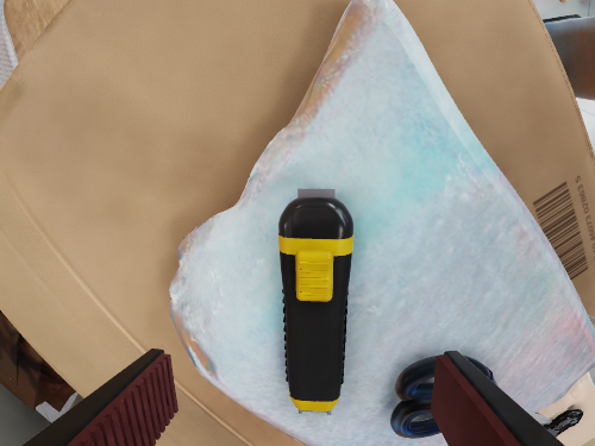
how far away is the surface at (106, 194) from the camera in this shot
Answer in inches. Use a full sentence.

The depth of the surface at (106, 194) is 10.5 inches.

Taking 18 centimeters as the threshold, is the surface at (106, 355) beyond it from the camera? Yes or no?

Yes

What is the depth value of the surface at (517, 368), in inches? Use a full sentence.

The range from the camera to the surface at (517, 368) is 8.3 inches.

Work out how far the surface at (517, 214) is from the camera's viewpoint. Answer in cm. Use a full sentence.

From where the picture was taken, the surface at (517, 214) is about 17.7 centimeters away.

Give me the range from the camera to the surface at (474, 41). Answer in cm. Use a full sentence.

From the viewpoint of this photo, the surface at (474, 41) is 20.8 centimeters away.

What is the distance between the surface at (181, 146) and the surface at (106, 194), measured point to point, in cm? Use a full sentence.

The straight-line distance between the surface at (181, 146) and the surface at (106, 194) is 7.8 centimeters.

